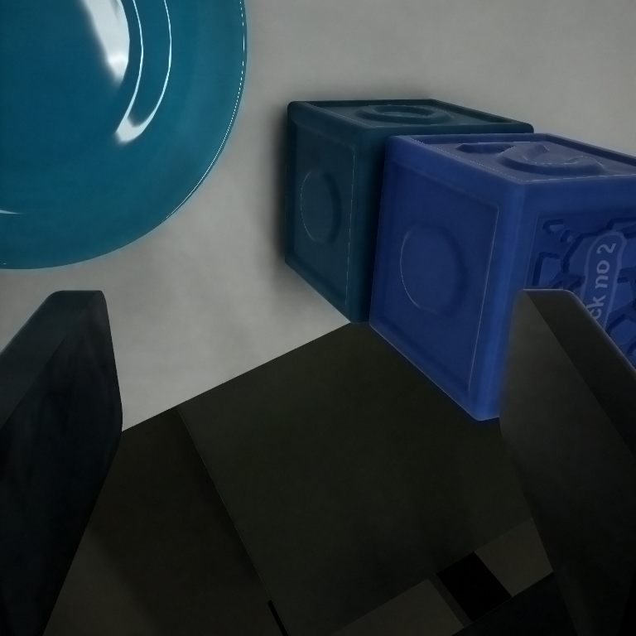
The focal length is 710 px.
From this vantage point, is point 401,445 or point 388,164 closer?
point 388,164

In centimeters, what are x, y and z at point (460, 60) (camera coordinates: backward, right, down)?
(-24.0, 4.8, -8.7)

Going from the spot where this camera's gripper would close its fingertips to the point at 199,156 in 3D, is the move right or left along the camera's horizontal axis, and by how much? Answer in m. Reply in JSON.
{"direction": "left", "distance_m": 0.028}

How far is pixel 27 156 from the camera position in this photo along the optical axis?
15.8 centimetres

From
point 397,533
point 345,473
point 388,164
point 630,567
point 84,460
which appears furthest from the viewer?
point 397,533

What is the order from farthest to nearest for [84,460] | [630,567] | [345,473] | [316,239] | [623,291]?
[345,473], [316,239], [623,291], [84,460], [630,567]

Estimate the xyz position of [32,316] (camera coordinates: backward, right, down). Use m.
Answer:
(-0.075, -0.030, 0.000)

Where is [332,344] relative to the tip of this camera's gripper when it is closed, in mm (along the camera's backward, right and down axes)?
(-744, 18, 27)

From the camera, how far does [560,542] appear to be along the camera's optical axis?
0.229 ft

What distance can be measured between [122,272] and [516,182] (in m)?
0.13

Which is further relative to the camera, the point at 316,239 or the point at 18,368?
the point at 316,239

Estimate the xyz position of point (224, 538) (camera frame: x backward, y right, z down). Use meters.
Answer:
(-1.147, -0.151, 0.357)

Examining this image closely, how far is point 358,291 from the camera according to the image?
197 millimetres

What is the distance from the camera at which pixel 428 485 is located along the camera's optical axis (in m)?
1.00

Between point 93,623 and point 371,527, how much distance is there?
482 mm

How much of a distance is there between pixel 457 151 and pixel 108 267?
11.3 cm

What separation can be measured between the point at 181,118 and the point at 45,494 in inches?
4.71

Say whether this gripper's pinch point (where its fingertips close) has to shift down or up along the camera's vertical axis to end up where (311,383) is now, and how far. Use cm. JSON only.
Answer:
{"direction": "down", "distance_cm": 7.3}

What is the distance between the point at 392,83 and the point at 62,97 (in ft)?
0.38

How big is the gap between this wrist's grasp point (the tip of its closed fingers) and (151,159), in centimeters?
9.6

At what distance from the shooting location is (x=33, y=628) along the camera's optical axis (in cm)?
6.3

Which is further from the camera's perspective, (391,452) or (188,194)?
(391,452)

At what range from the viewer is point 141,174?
0.17 meters

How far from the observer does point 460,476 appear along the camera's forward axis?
101.5 cm

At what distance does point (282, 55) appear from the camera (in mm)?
215

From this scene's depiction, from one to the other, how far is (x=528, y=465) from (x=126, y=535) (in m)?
1.08

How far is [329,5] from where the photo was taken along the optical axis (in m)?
0.21
